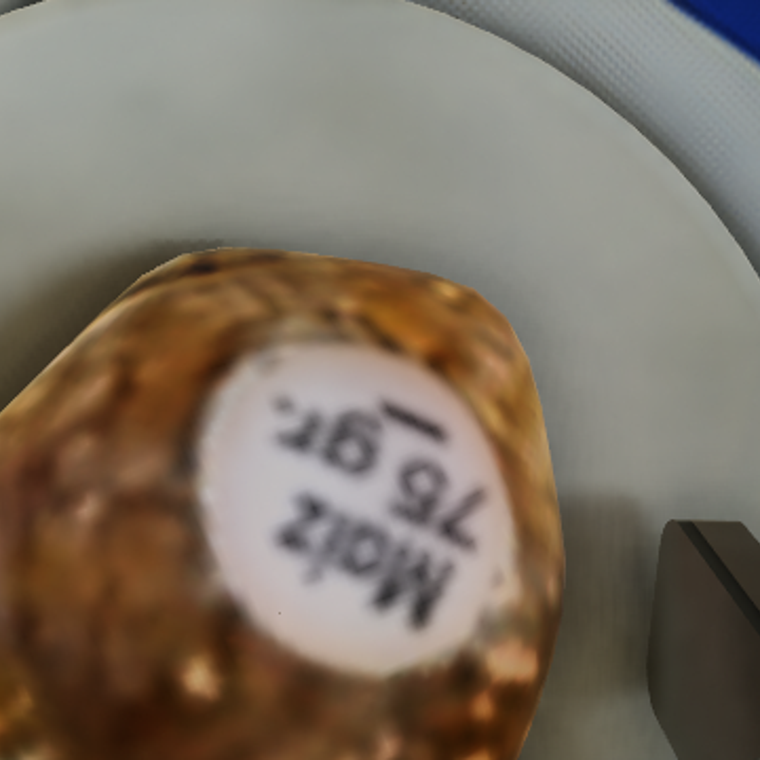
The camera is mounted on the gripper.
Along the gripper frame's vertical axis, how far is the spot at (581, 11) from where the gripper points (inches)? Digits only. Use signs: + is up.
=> 2.3
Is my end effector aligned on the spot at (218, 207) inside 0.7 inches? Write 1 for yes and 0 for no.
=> 0
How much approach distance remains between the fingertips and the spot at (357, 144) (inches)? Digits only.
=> 0.5
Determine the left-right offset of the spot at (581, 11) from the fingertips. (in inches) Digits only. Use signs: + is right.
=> 1.5
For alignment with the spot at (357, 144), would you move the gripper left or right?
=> right
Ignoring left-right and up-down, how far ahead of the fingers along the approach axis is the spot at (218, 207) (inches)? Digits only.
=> 0.4
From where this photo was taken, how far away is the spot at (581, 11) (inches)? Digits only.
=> 6.5
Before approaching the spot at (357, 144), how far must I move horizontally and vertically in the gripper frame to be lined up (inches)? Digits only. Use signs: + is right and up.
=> 0.4, 1.8
